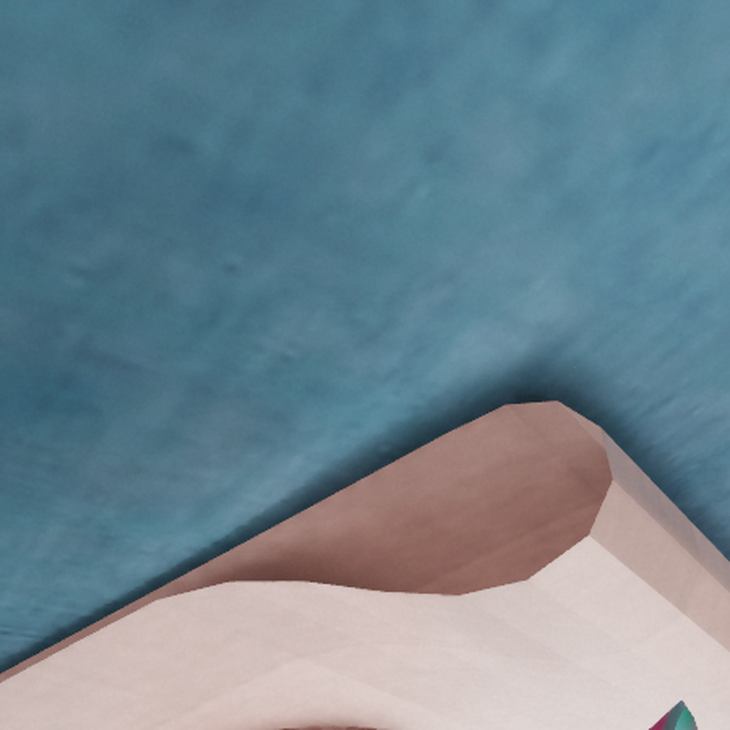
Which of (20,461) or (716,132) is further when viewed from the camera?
(20,461)

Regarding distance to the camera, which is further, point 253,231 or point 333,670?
point 333,670

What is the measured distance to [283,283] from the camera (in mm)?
170

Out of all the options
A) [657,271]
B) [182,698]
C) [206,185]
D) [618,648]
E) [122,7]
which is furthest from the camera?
[182,698]

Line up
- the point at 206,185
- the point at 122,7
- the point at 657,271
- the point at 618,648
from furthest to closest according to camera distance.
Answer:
the point at 618,648, the point at 657,271, the point at 206,185, the point at 122,7

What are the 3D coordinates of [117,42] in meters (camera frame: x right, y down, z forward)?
(-0.028, -0.036, 0.133)

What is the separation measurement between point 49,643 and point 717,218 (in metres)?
0.156

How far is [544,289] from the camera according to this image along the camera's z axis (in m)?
0.185

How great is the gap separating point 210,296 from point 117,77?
40 millimetres

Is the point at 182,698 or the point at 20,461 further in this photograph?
the point at 182,698

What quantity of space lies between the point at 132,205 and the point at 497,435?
87 mm

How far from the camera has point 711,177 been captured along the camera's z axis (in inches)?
6.79

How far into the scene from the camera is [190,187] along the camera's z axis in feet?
0.499

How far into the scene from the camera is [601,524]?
0.186 metres

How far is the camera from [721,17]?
148mm

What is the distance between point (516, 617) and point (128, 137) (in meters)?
0.108

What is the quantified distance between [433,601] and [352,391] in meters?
0.039

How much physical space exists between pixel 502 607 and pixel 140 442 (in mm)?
67

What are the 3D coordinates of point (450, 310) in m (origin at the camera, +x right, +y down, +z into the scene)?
(0.014, -0.009, 0.184)

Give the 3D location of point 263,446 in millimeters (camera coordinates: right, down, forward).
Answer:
(-17, 14, 202)

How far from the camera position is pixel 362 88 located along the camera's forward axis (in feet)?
0.477

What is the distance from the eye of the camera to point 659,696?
0.254 metres

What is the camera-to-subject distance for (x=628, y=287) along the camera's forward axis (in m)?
0.189
